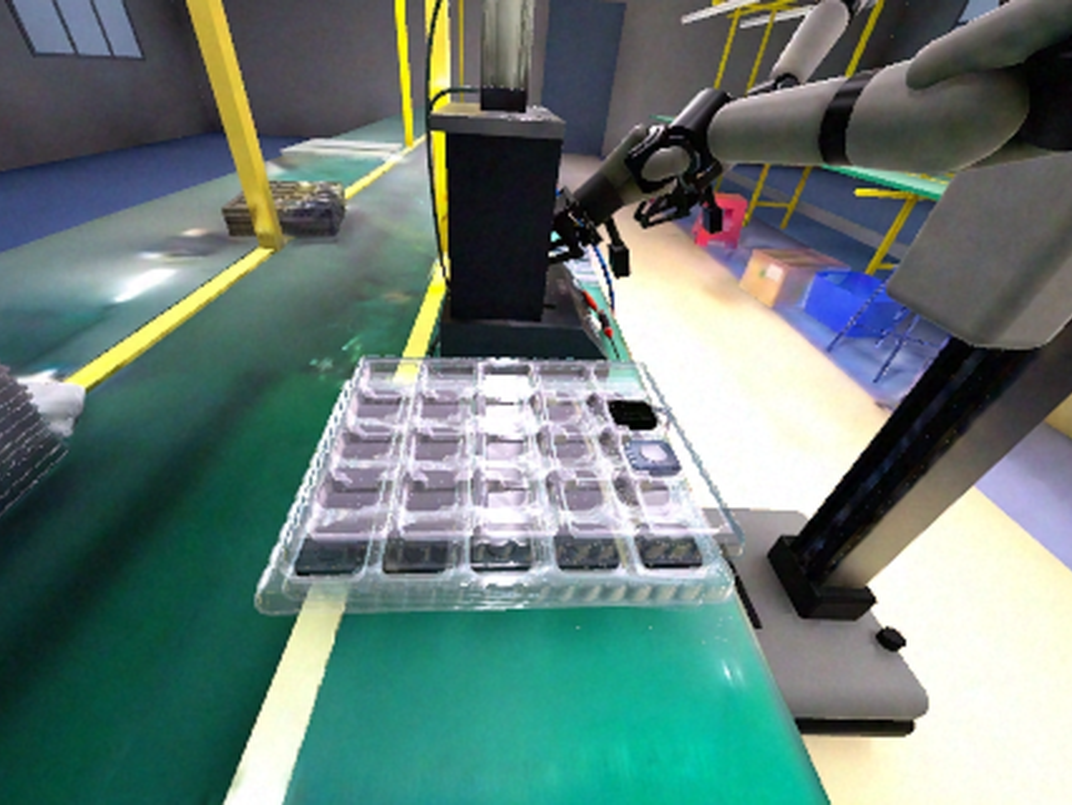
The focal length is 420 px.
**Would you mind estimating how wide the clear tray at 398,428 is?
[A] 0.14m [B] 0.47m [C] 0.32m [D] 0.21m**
[C]

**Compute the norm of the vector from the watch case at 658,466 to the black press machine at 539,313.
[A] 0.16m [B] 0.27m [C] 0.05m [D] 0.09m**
[B]

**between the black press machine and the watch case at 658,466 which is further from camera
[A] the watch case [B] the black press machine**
[B]

